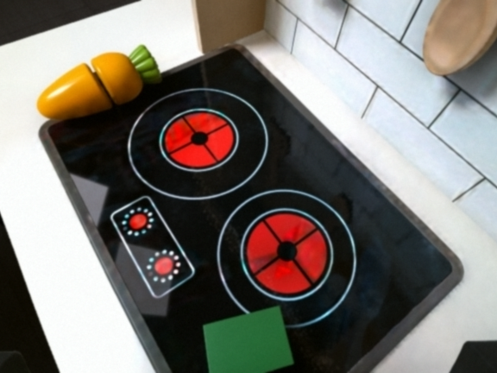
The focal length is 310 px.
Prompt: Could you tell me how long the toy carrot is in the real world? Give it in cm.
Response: 9.0

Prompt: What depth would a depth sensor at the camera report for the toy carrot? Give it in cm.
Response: 22.2

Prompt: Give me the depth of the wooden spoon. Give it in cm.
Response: 15.5

